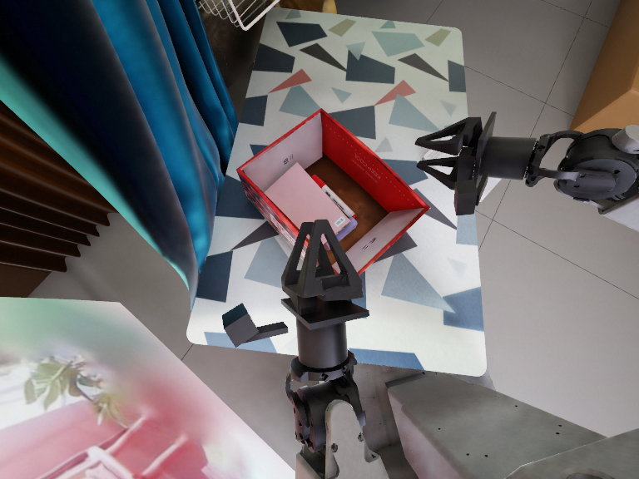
(1) Range to pixel (327, 209)?
Solution: Roughly 505 mm from the viewpoint.
(2) How far away from the viewer does pixel (621, 471) sit?
Solution: Close to 181 mm.
(3) Estimate the camera's range to pixel (597, 68).
Solution: Its depth is about 1373 mm.
(4) Which of pixel (607, 178) or pixel (419, 163) is the shorter distance from the camera?
Solution: That's pixel (607, 178).
(5) From the camera's point of view, is pixel (610, 140) or pixel (366, 395) farther away?
Solution: I'd go with pixel (366, 395).
